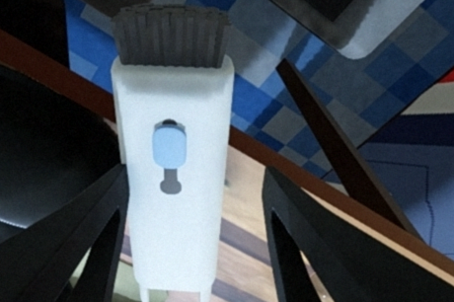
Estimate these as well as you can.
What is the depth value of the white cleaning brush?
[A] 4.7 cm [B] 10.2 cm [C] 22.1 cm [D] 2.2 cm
B
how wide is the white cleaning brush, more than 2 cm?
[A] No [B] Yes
B
